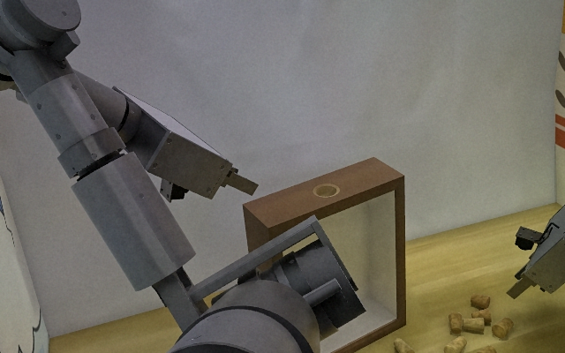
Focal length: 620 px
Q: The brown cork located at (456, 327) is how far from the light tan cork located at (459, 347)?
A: 4.4 cm
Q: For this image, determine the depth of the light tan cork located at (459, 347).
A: 90.9 cm
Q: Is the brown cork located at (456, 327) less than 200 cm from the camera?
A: yes
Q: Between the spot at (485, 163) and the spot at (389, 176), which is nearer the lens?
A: the spot at (389, 176)
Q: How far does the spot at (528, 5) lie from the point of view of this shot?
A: 106.8 cm
